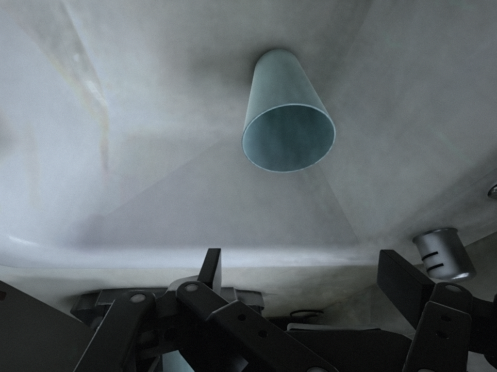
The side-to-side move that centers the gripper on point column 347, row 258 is 9.9 centimetres right.
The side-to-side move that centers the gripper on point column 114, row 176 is 19.0 centimetres left.
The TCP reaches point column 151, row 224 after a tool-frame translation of 14.0 centimetres left, 3.3 centimetres down and 15.4 centimetres forward.
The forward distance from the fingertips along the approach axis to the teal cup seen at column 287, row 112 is 19.7 centimetres.
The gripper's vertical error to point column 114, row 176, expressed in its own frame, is 1.9 centimetres up.
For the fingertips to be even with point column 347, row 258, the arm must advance 17.3 centimetres.
